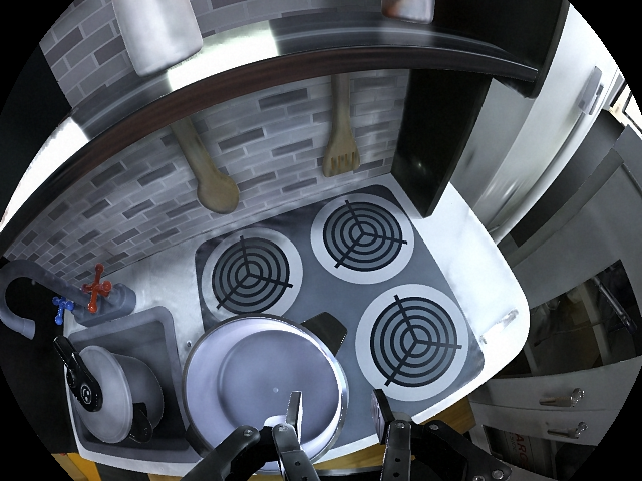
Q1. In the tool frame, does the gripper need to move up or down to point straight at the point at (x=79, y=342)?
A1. down

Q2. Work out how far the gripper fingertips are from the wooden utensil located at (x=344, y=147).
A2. 22.9 cm

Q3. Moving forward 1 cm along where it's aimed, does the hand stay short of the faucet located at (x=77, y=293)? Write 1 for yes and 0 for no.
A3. 1

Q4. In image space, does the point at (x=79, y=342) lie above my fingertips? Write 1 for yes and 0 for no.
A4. 1

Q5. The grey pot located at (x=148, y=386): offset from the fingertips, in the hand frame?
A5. left by 23.1 cm, down by 7.2 cm, forward by 6.7 cm

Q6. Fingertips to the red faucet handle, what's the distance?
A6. 26.8 cm

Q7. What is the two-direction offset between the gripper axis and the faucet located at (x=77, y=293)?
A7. left by 30.3 cm, up by 5.0 cm

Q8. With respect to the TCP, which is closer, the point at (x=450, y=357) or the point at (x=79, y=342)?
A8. the point at (x=450, y=357)

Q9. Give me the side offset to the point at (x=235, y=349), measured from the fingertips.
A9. left by 9.4 cm

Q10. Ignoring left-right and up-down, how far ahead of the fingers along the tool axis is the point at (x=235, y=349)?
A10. 6.0 cm

